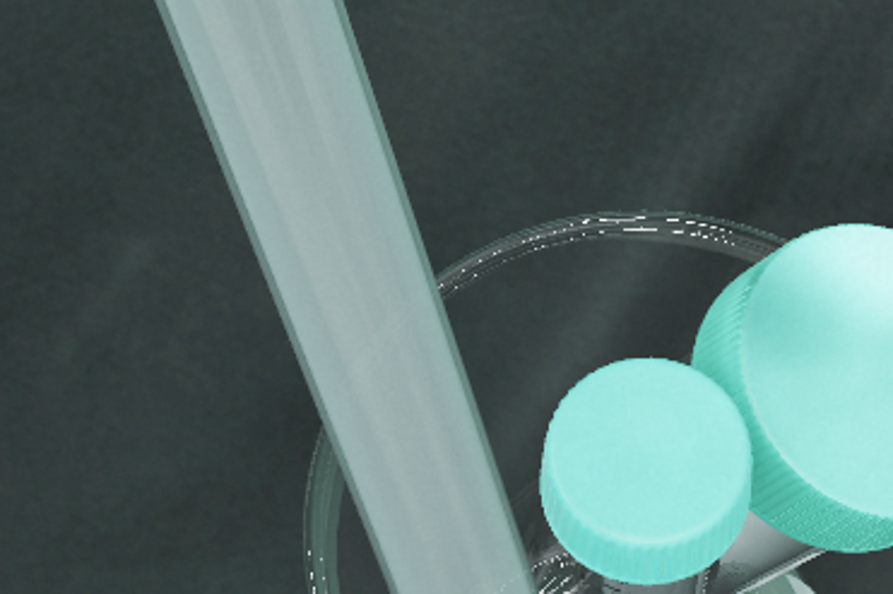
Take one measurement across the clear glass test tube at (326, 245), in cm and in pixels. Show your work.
True size ≈ 1.6 cm
Edges: (262, 267), (413, 217)
Apparent size = sqrt((413 - 262)^2 + (267 - 217)^2) = 159 px
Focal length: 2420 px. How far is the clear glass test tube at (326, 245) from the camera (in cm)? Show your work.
Depth = focal length * true size / apparent size = 2420 * 1.6 / 159 = 24.4 cm
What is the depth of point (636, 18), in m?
0.408
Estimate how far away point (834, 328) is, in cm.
25.5
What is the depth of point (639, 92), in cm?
40.1
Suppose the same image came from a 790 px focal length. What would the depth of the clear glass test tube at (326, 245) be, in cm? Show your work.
Depth = focal length * true size / apparent size = 790 * 1.6 / 159 = 7.9 cm
